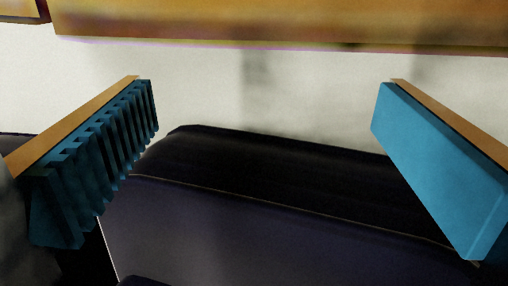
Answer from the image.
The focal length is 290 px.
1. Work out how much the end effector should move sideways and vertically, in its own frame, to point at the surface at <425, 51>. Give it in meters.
0.056 right and 0.011 up
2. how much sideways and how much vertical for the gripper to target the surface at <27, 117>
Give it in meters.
0.140 left and 0.040 down
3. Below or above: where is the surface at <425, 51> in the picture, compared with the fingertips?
Above.
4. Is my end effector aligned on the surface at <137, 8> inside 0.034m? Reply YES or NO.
NO.
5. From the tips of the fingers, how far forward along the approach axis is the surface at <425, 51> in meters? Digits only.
0.022
